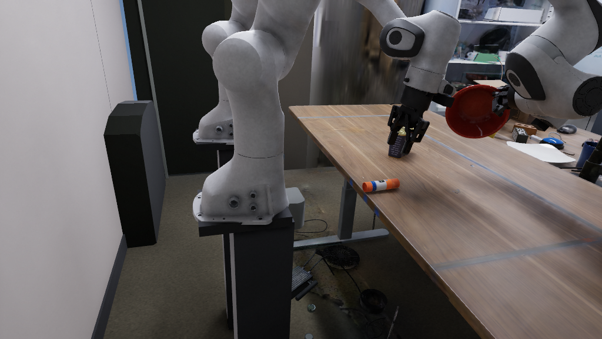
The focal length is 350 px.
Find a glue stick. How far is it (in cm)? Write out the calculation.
Position in the image: (387, 184)
Edge pixels: (362, 187), (392, 183)
Apparent span = √((392 - 362)² + (187 - 183)²) = 30 px
Physical span ≈ 8.3 cm
Distance = focal length × physical span / apparent span = 350 × 8.3 / 30 = 96.8 cm
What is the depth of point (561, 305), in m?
0.605
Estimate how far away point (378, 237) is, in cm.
224.0
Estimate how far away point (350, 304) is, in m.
1.737
